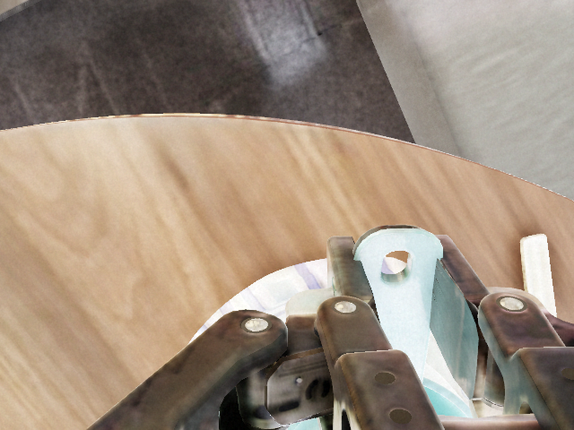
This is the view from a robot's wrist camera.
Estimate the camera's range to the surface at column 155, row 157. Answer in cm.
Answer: 24.2
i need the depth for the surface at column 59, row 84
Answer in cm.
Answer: 127.2
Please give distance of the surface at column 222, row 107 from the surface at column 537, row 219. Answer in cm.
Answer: 109.2
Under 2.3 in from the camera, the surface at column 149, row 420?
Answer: no
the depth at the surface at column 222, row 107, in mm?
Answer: 1297
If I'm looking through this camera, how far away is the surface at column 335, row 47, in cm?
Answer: 128.7
